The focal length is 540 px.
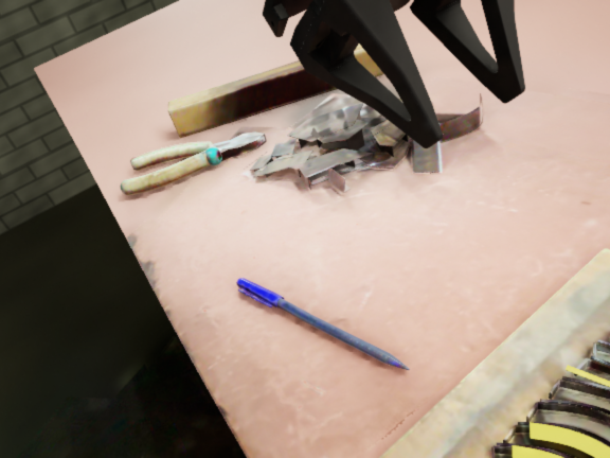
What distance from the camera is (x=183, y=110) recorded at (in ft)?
2.03

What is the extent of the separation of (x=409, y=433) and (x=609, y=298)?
0.15 m

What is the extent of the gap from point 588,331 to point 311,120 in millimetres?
333

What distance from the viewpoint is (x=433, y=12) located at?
27.9 cm

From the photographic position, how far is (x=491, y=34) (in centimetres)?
25.0

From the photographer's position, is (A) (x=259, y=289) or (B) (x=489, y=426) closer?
(B) (x=489, y=426)

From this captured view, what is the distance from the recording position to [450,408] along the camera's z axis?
309mm

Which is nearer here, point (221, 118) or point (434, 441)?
point (434, 441)

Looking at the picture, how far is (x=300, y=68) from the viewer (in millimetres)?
614

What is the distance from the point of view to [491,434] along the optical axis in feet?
0.96

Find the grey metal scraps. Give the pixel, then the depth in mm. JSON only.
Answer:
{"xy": [338, 120], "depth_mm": 541}

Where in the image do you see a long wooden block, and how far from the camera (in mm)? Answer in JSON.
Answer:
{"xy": [286, 81], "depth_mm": 619}

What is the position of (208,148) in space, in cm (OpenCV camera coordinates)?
(-10.5, -8.6, 57.0)

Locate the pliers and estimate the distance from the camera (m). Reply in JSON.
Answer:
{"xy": [211, 154], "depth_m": 0.564}

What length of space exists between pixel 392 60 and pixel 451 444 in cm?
20.2

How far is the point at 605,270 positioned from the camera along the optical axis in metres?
0.35

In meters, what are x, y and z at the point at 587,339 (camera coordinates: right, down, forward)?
(0.163, 0.064, 0.323)

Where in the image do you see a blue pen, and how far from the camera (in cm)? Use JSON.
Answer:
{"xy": [286, 305], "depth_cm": 39.9}

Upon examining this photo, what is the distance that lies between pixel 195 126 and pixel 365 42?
44.0cm

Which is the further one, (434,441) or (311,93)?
(311,93)

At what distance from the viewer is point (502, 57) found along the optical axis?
25.1 cm
